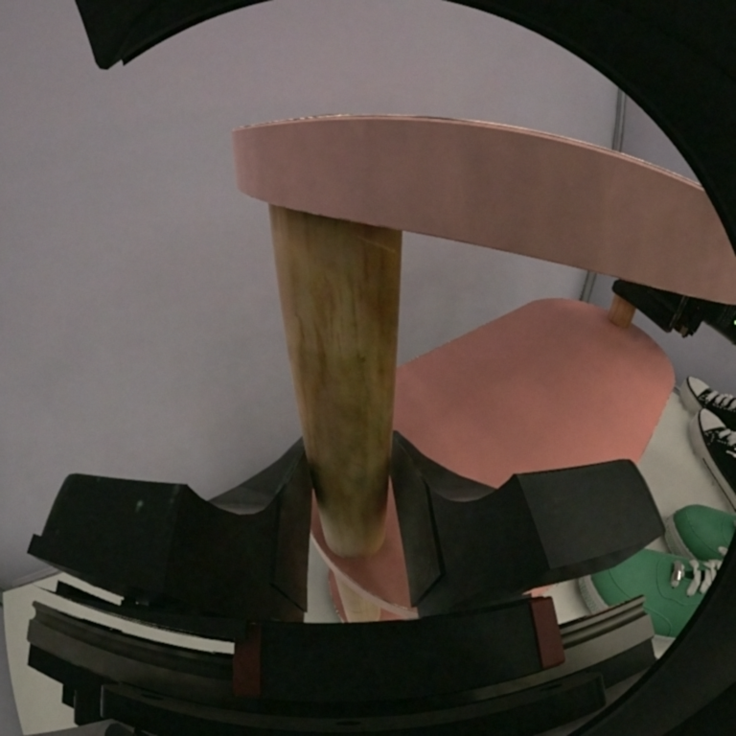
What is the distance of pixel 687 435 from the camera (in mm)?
437

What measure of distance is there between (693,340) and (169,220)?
894mm

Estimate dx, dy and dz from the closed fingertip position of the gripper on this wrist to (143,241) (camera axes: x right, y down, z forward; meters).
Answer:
(-0.161, -0.120, 0.078)

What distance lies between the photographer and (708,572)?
7.57 inches

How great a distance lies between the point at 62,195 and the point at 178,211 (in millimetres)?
93

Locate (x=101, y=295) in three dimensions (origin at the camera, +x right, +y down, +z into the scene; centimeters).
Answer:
(-20.6, -5.6, 22.1)

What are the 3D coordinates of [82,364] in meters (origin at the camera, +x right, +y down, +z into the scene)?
(-0.237, -0.003, 0.234)

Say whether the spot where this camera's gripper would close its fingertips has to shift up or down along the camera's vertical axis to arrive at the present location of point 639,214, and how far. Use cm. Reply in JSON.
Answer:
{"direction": "up", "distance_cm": 4.3}

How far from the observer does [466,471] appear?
193 mm

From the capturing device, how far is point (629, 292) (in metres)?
0.30

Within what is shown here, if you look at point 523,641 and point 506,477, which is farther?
point 506,477

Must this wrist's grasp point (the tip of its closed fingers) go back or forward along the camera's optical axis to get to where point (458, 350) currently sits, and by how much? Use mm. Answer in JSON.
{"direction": "forward", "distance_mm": 142}

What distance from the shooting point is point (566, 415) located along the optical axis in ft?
0.74

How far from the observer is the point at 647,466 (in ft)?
1.31

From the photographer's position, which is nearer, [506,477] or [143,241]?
[506,477]

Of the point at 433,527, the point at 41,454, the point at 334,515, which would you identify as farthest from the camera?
the point at 41,454

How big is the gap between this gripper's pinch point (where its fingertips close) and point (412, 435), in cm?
8.0

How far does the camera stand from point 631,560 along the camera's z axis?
0.25 m

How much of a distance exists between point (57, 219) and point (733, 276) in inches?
12.61

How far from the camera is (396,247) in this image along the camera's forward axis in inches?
2.89

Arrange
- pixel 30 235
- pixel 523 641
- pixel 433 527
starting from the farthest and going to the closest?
pixel 30 235
pixel 433 527
pixel 523 641

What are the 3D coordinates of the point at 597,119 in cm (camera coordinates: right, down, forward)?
(41.4, -44.9, 44.6)

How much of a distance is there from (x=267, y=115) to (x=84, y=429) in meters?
0.32

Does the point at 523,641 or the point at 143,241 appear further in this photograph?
the point at 143,241

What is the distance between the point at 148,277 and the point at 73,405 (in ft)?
0.45

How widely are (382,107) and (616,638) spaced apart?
14.23 inches

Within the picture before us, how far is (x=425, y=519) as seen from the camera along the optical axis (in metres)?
0.09
